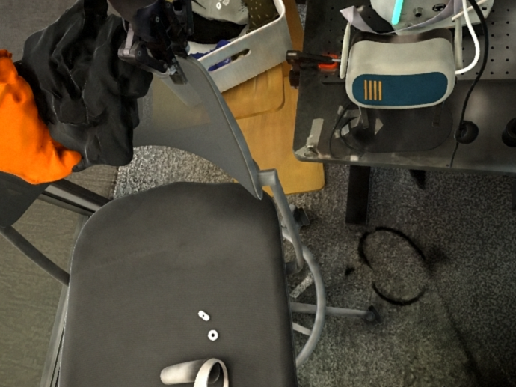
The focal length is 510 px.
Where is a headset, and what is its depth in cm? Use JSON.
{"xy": [408, 64], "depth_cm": 76.6}
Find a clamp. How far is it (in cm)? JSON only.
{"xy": [294, 75], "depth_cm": 110.5}
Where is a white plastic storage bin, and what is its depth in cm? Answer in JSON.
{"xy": [277, 36], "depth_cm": 104.5}
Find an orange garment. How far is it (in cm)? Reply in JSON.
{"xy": [19, 151], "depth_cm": 79.8}
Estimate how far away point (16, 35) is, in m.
2.279
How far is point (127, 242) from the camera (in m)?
1.084
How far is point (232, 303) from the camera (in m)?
0.988
